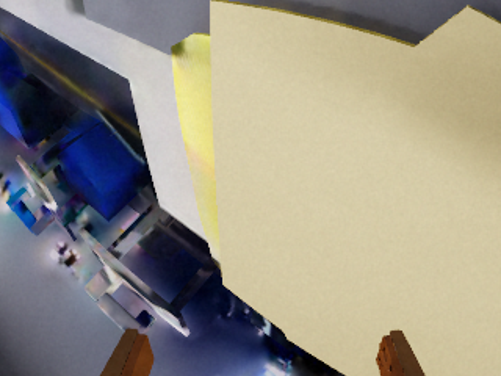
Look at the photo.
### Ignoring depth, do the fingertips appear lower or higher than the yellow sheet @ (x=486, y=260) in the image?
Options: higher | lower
lower

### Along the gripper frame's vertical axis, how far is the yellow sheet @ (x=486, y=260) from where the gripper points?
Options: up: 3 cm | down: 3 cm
down: 3 cm

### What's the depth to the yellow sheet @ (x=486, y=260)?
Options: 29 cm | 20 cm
20 cm

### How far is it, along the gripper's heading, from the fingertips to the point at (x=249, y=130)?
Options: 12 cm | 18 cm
18 cm

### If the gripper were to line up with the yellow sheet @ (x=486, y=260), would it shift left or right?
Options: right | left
right

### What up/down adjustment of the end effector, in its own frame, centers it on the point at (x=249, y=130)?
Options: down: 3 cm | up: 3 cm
up: 3 cm

